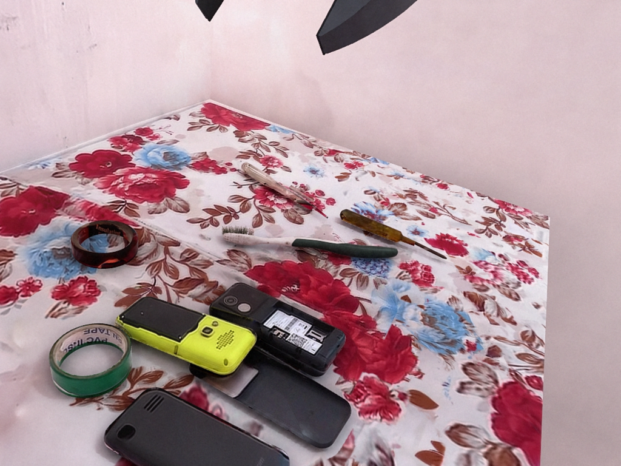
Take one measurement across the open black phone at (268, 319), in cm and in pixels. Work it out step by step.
Real size: about 11.0 cm
Opposite edges: (222, 293), (335, 358)
Size in pixels = sqrt((335 - 222)^2 + (358 - 293)^2) = 130 px
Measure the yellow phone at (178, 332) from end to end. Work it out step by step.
Real size: about 10.4 cm
Opposite edges: (120, 313), (246, 355)
Size in pixels = sqrt((246 - 120)^2 + (355 - 313)^2) = 133 px
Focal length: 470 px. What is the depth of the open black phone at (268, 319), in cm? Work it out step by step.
Distance = focal length * real size / size in pixels = 470 * 11.0 / 130 = 39.8 cm
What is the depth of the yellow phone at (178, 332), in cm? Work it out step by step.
Distance = focal length * real size / size in pixels = 470 * 10.4 / 133 = 36.8 cm
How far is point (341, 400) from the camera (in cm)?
33.1
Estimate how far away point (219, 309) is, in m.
0.382
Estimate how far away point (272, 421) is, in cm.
31.4
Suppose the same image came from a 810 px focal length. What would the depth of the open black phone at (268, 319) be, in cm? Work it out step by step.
Distance = focal length * real size / size in pixels = 810 * 11.0 / 130 = 68.5 cm
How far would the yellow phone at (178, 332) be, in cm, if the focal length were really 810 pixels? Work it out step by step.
Distance = focal length * real size / size in pixels = 810 * 10.4 / 133 = 63.3 cm
